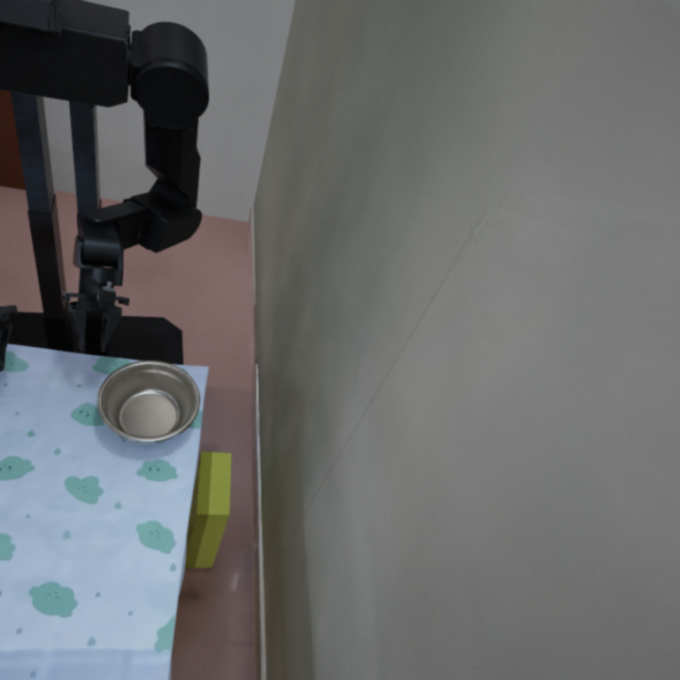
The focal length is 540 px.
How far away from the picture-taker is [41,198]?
1.127m

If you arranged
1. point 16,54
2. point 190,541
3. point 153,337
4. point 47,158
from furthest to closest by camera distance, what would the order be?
point 153,337
point 190,541
point 47,158
point 16,54

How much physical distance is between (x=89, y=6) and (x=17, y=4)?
0.571ft

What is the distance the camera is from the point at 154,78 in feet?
2.813

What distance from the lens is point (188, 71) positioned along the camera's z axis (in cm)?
85.5

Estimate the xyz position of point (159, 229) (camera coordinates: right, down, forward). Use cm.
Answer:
(-37.1, -22.7, 110.5)

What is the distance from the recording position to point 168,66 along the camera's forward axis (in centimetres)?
84.3

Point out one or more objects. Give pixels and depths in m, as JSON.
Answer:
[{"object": "steel bowl", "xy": [123, 395], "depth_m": 1.046}]

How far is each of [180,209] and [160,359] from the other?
0.791 metres

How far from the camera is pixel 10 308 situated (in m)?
0.878

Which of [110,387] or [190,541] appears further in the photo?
[190,541]

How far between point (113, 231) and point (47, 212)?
0.973 feet

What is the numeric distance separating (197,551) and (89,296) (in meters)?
0.934

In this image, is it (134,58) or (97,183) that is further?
(97,183)

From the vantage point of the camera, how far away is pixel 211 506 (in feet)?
4.568

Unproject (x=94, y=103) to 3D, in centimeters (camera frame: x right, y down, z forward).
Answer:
(-40.2, -38.7, 87.8)

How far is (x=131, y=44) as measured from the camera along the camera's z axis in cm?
86.9

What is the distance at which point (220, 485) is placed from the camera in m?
1.436
